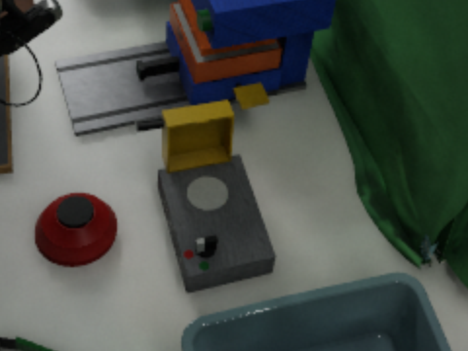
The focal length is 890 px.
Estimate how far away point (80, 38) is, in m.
1.450
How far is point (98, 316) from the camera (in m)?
1.124
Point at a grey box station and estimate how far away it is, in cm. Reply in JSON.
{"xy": [201, 227], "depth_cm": 119.1}
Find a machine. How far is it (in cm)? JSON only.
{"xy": [264, 45], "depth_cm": 136.6}
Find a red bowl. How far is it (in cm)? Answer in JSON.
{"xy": [86, 233], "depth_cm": 115.9}
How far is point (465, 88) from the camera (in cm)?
110.1
